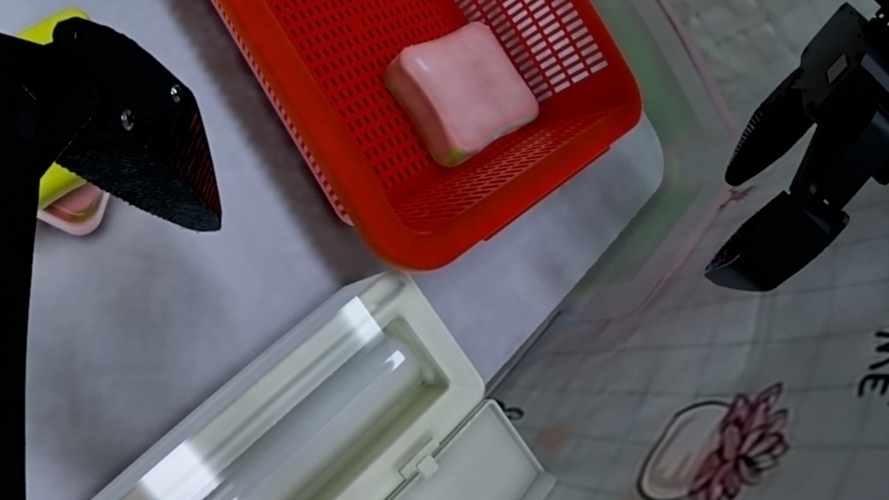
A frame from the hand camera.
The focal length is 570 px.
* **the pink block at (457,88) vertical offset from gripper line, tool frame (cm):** up by 19.6
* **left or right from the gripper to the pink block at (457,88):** right
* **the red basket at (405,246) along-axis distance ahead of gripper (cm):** 6.8
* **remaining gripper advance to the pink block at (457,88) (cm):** 16.6
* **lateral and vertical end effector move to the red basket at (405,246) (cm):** right by 5.6, then up by 5.9
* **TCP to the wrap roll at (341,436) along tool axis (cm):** 9.7
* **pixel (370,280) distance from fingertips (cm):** 12.6
